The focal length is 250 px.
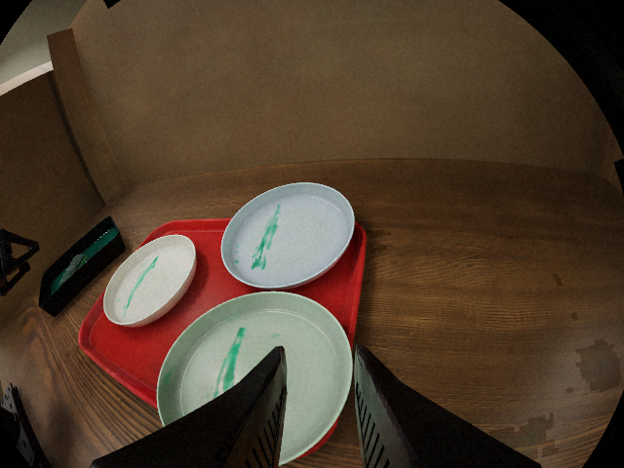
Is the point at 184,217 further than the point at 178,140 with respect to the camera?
No

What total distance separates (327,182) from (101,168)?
0.86 meters

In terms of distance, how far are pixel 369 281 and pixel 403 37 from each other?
0.43 meters

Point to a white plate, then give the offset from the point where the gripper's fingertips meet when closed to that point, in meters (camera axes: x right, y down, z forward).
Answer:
(137, 300), offset (-0.265, 0.053, 0.215)

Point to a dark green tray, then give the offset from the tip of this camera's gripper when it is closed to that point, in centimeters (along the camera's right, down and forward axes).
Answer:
(106, 252), offset (-42.4, -1.1, 30.4)

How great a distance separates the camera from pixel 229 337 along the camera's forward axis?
0.24 meters

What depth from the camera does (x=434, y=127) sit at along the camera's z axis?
435 millimetres

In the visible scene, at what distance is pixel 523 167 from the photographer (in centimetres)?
39.6

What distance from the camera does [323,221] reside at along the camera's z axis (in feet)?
1.13

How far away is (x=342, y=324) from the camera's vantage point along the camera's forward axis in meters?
0.23

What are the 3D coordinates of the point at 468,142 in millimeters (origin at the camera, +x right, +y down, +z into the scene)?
(326, -190, 430)

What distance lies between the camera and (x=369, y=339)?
22.0 cm

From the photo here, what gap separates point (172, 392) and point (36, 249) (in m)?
0.33

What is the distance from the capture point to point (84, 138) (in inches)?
23.37

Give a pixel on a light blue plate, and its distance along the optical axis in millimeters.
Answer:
[312, 234], 332 millimeters

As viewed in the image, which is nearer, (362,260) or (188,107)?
(362,260)

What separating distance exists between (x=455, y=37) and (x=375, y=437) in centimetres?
54.2

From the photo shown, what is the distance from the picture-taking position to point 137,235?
0.48 meters

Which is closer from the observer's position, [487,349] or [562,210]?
[487,349]

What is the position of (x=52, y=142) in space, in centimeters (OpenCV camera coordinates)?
(-87.5, -30.7, 47.8)
